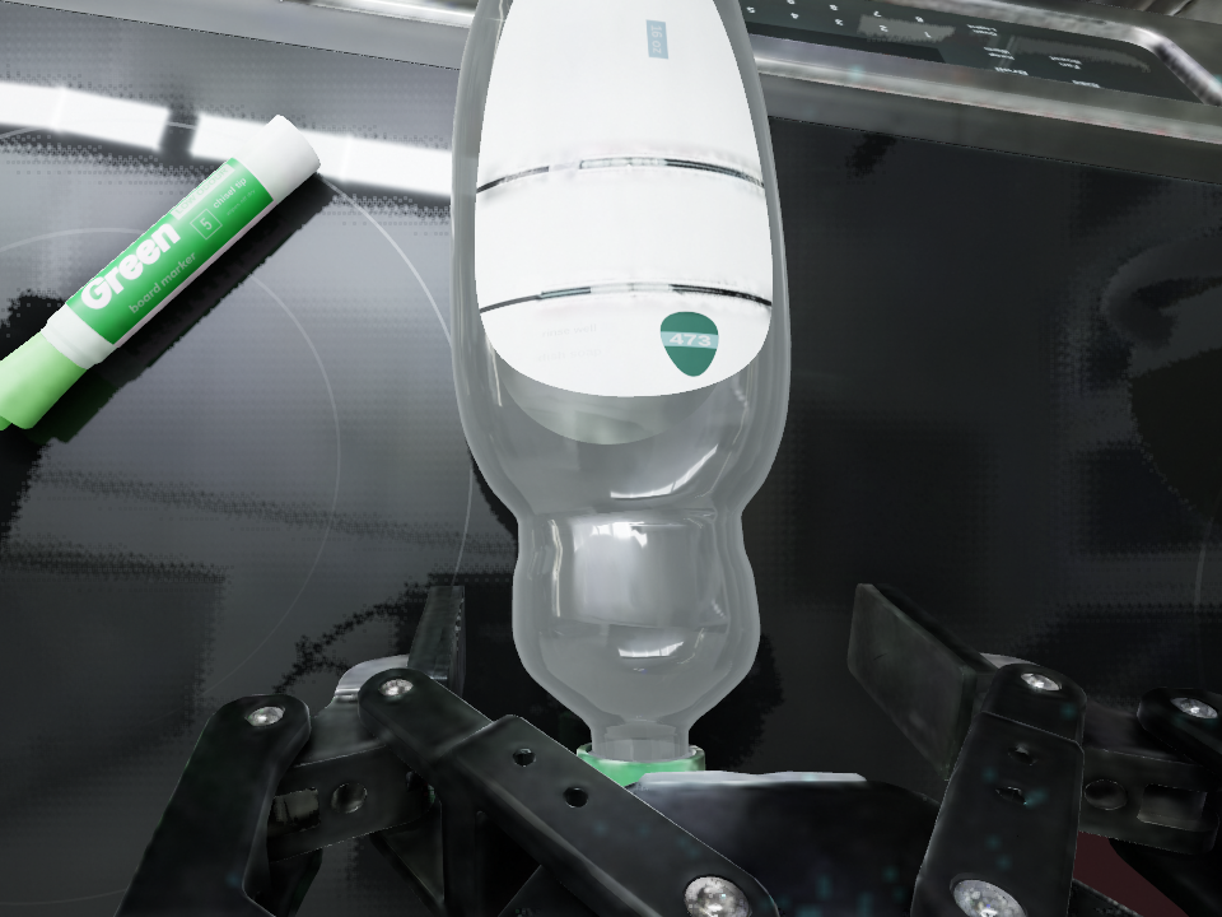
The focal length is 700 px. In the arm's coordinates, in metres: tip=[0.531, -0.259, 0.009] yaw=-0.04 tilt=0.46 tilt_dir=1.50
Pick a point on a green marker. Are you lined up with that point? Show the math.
Green marker: pixel (97, 312)
Spot straight below the gripper: (625, 598)
Error right in the image ≈ -0.148 m
Error up in the image ≈ 0.078 m
Image right, in the arm's axes = (cos(yaw), sin(yaw)) = (cos(-0.04), sin(-0.04)) = (0.999, -0.040)
Image up, in the arm's axes = (-sin(yaw), cos(yaw)) = (0.040, 0.999)
Move = error right × image right + error up × image up = -0.148 × (0.999, -0.040) + 0.078 × (0.040, 0.999) = (-0.145, 0.084) m
New position = tip + move = (0.531, -0.259) + (-0.145, 0.084) = (0.386, -0.175) m
Distance to move = √((-0.145)² + 0.084²) = 0.168 m
Lined up (within 0.02 m)? 0.168 ≥ 0.02, so no
